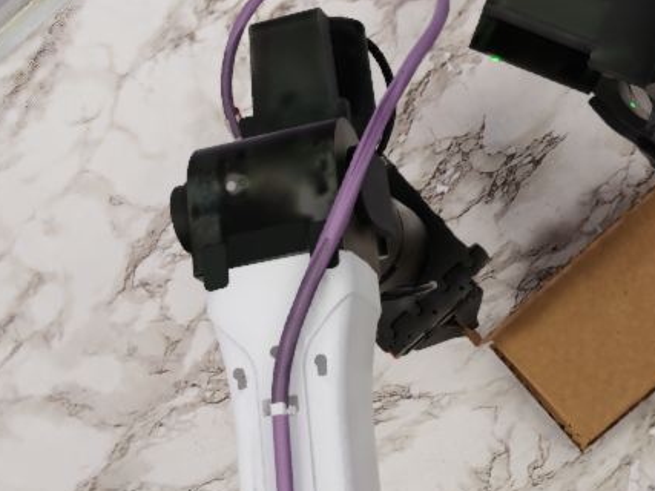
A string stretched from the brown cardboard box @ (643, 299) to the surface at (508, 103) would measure 7.1 in.
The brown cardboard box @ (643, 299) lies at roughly 27.6 in from the camera.
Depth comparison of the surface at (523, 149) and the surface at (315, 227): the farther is the surface at (523, 149).
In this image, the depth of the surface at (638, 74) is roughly 18.2 in.
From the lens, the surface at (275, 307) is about 17.6 in away.
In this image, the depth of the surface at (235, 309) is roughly 17.8 in.
